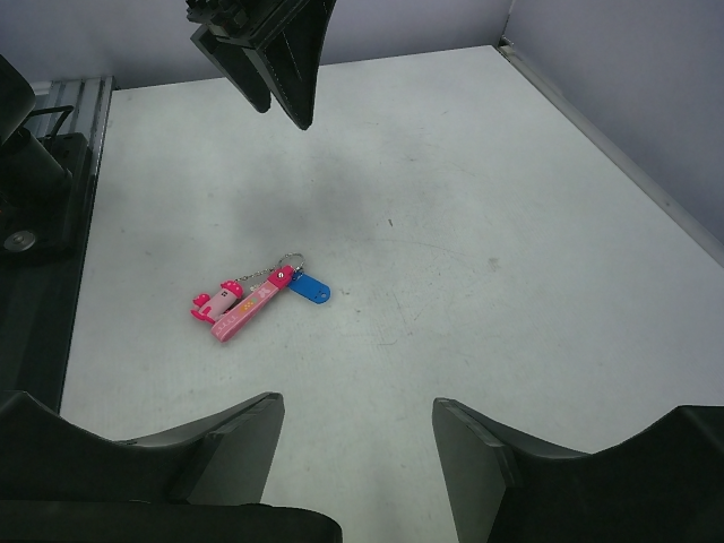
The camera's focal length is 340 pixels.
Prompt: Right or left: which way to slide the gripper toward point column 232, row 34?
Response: left

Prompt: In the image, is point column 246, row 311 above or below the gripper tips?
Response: above

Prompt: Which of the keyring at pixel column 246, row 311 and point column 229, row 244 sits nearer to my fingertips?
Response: the keyring

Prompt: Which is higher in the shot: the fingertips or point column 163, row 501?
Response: the fingertips

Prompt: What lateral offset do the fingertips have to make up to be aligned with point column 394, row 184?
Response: right by 3.9 centimeters

